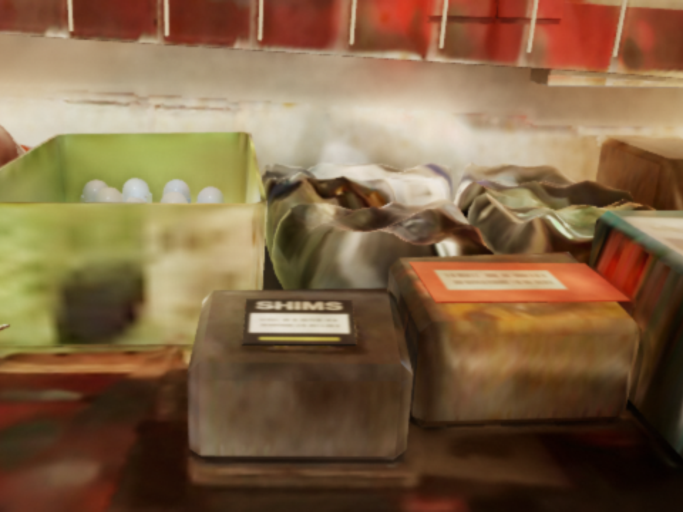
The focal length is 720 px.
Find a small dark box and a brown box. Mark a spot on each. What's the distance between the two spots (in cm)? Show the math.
Small dark box: at (313, 354), depth ≈ 22.5 cm
Brown box: at (504, 353), depth ≈ 24.0 cm
Difference in the image plane ≈ 6.5 cm
Depth difference = 24.0 - 22.5 = 1.5 cm
Distance = √(difference in the image plane² + depth difference²) = √(6.5² + 1.5²) = 6.7 cm
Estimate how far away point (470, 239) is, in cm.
33.1
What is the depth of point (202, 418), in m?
0.220
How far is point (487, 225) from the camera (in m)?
0.357
